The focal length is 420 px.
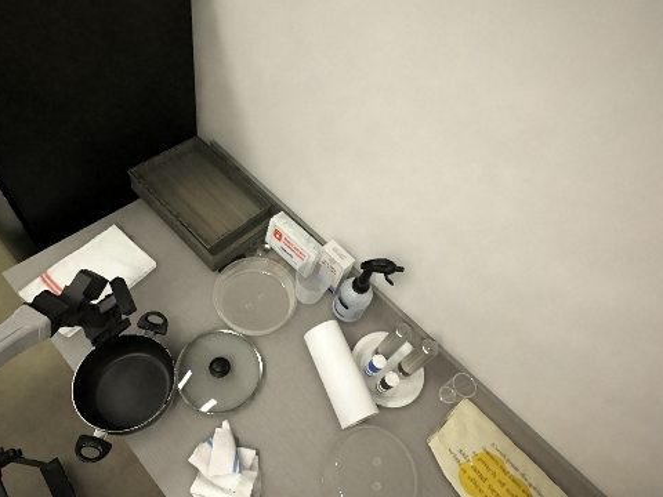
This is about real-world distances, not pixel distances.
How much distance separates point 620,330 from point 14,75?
4.660 ft

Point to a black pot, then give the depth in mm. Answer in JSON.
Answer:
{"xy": [111, 384], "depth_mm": 1111}

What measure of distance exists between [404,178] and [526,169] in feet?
0.94

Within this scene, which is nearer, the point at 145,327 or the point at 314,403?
the point at 145,327

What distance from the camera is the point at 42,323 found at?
0.76m

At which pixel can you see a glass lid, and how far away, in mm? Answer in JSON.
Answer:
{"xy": [205, 363], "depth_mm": 1172}

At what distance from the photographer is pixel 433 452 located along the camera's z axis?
1.21m

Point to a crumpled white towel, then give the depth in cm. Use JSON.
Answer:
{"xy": [209, 460], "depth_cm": 104.4}

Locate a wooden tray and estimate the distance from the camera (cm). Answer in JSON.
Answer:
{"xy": [189, 195], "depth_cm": 144.1}

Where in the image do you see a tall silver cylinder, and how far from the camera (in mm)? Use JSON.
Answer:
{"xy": [417, 356], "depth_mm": 1173}

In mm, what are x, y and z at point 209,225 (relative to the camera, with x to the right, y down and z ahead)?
(-411, -76, 1394)

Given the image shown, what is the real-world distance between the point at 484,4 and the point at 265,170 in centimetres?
86.5

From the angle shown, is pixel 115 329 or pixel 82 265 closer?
pixel 115 329

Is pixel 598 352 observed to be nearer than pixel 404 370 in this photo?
Yes

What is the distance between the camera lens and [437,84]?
32.85 inches

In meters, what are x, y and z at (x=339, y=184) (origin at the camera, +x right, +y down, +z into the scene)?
(0.019, -0.181, 1.198)

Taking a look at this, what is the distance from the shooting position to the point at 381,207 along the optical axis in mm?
1132

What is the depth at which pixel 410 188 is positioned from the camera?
1027 mm

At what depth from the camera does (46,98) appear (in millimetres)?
1035

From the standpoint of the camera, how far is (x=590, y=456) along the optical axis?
1120 millimetres

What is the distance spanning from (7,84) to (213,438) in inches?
39.26

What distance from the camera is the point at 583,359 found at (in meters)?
0.96
